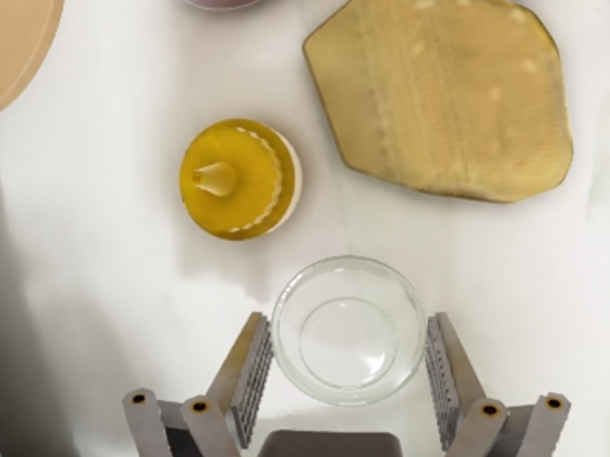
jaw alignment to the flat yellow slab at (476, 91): Right by 5.8 centimeters, up by 9.5 centimeters
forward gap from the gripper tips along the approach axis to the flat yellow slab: 4.8 centimeters
